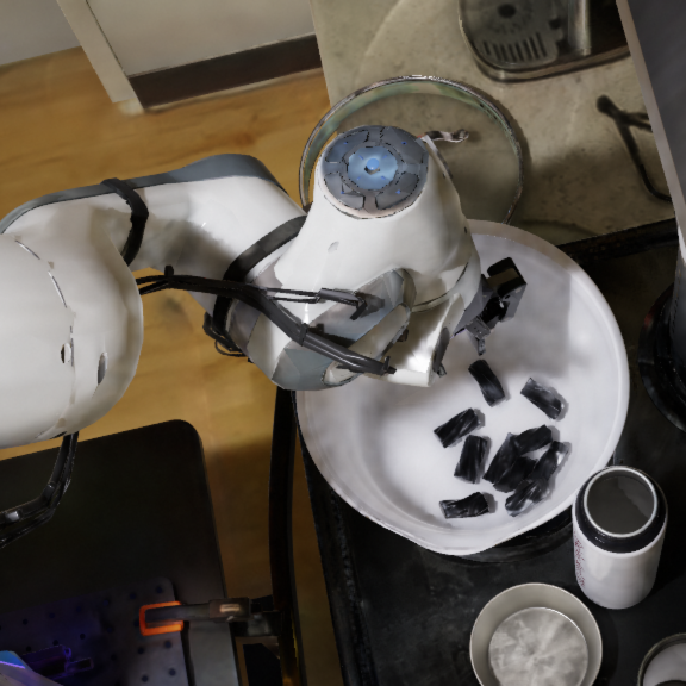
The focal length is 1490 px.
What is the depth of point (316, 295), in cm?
92.3
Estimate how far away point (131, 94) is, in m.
2.61
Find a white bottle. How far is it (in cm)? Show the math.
Position in the image: (635, 521)
Opposite edges: (574, 537), (664, 537)
Size in the image = 664 - 574 = 90 px
Physical size ~ 6.9 cm
Depth = focal length * physical size / size in the image = 1490 * 6.9 / 90 = 114.2 cm
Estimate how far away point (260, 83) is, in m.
2.61
